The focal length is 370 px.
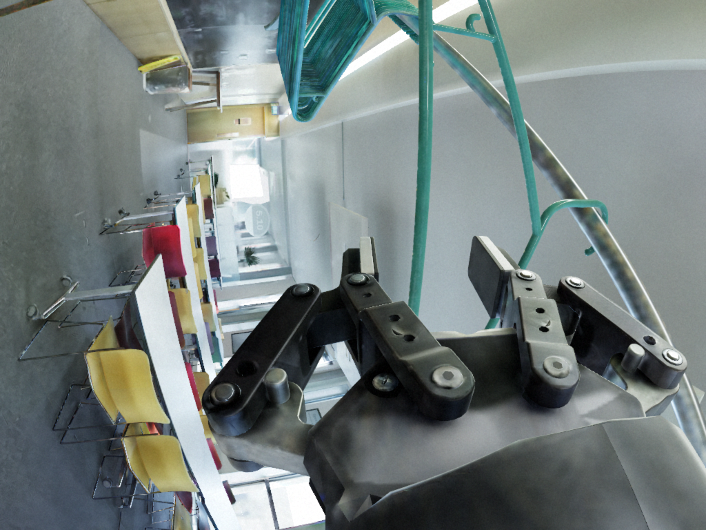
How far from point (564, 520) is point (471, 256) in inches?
5.64

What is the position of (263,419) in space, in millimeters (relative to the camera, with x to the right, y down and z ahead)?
(-21, 36, 79)

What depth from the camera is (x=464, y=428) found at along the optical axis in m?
0.068

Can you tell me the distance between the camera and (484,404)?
0.074m

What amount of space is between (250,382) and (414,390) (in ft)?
0.122

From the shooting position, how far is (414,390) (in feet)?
0.236

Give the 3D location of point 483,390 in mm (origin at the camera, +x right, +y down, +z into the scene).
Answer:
(30, 29, 77)

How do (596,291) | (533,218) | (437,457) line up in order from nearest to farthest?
(437,457) < (596,291) < (533,218)

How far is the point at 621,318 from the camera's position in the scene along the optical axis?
0.095 m

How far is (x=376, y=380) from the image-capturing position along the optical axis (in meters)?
0.082

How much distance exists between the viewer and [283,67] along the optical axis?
696 millimetres

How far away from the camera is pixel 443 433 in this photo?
0.221 feet

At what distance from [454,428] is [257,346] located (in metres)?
0.053

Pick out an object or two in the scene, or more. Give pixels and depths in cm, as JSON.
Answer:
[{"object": "green hanger", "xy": [488, 15], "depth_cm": 19.0}]

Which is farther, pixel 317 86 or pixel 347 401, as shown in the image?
pixel 317 86

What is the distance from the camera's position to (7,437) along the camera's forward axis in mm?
987

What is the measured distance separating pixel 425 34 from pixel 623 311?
179mm

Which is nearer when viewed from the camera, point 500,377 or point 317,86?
point 500,377
